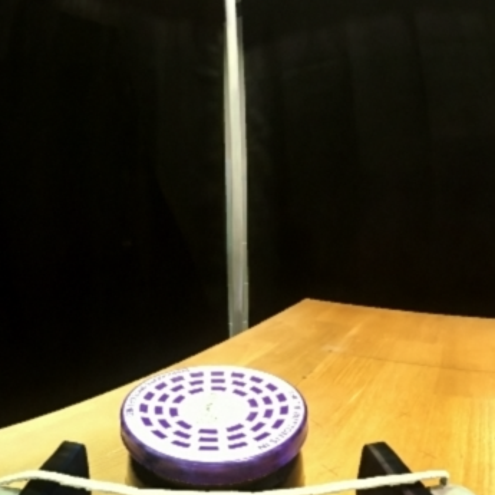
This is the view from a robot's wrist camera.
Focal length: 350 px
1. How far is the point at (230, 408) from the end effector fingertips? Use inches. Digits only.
0.8
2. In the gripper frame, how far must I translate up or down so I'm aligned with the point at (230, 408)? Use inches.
up by 0.5
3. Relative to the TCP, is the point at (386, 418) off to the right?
Yes
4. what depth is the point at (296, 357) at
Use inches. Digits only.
17.0
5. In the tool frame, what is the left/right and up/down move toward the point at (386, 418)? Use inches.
right by 6.3; down by 3.9
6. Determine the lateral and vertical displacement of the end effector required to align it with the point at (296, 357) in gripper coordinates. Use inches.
right by 4.0; down by 3.1
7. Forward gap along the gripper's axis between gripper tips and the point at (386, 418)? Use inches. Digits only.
7.3
